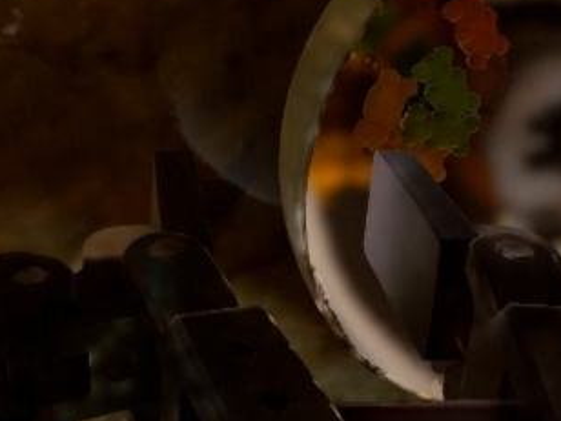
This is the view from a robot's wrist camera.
As the crow flies, pixel (285,90) to the red gummy bear at (476,44) is 4.8 cm.
The distance from the camera to the green gummy bear at (410,132) comes out to 24.0 cm.
The depth at the red gummy bear at (476,44) is 23.5 cm.
The depth of the orange gummy bear at (388,92) is 23.2 cm.
distance from the green gummy bear at (410,132) to the orange gummy bear at (388,92) is roughly 1.4 cm
Given pixel (68,361) and pixel (285,90), the farther one from the lens is pixel (285,90).
The depth of pixel (385,281) is 16.7 cm.
